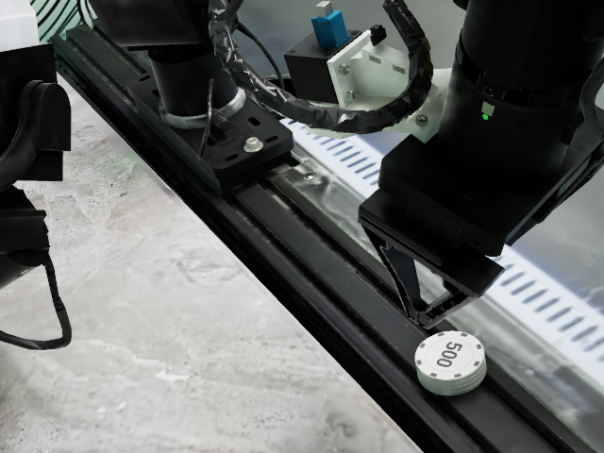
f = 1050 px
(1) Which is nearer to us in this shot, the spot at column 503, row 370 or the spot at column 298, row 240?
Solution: spot at column 503, row 370
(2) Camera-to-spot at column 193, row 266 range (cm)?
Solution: 74.3
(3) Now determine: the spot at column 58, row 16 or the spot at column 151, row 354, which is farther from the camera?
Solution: spot at column 58, row 16
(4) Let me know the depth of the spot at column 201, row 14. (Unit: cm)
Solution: 77.1
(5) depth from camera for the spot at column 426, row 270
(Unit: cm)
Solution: 68.4
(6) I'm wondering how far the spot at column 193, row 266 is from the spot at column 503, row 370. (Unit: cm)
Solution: 24.4
